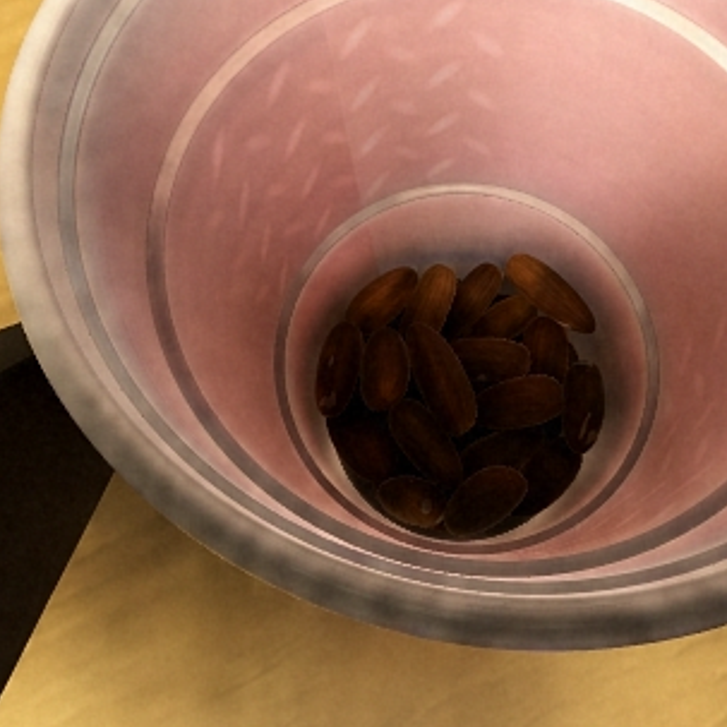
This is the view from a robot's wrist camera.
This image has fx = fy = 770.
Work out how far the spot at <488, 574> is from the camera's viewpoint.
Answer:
about 3.2 inches
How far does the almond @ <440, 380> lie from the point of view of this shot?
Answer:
about 6.0 inches
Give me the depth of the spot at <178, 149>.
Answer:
about 3.9 inches
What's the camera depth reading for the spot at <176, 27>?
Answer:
about 3.6 inches
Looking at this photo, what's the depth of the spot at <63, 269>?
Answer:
about 2.8 inches
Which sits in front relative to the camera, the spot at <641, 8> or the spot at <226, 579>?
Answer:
the spot at <641, 8>
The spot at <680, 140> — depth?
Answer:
about 4.5 inches
